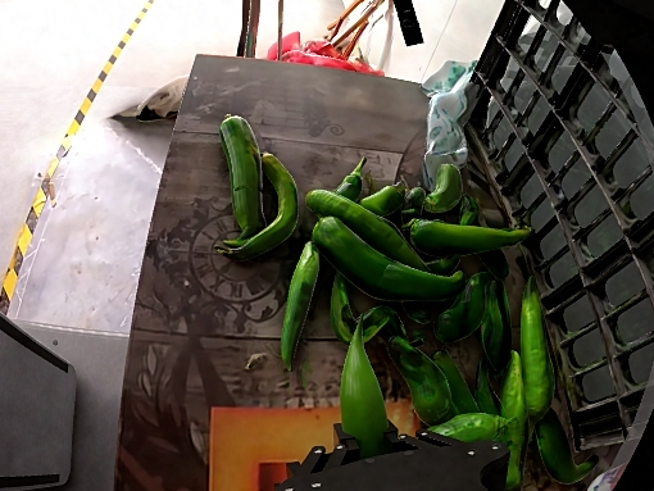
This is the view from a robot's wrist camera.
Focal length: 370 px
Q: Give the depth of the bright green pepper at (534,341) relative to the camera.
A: Roughly 10.7 inches.
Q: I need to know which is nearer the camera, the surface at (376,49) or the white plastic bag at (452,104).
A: The white plastic bag at (452,104).
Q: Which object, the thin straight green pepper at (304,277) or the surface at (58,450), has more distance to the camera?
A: The surface at (58,450).
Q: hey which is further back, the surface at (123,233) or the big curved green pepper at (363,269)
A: The surface at (123,233).
